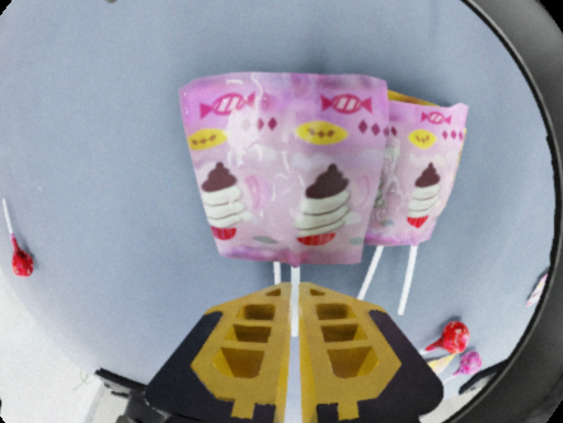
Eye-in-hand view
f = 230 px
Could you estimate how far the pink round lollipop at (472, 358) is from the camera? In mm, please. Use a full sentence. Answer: From the viewpoint of this photo, the pink round lollipop at (472, 358) is 161 mm away.
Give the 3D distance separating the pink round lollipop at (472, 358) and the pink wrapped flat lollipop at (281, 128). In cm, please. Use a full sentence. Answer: The distance separating the pink round lollipop at (472, 358) and the pink wrapped flat lollipop at (281, 128) is roughly 30 cm.
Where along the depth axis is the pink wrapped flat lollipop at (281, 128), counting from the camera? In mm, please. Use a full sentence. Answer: Measured from the camera, the pink wrapped flat lollipop at (281, 128) is 58 mm away.
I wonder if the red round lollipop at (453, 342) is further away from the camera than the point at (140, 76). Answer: yep
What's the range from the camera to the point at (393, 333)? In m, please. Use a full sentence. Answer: From the viewpoint of this photo, the point at (393, 333) is 0.05 m away.
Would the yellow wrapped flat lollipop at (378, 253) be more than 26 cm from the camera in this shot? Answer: nope
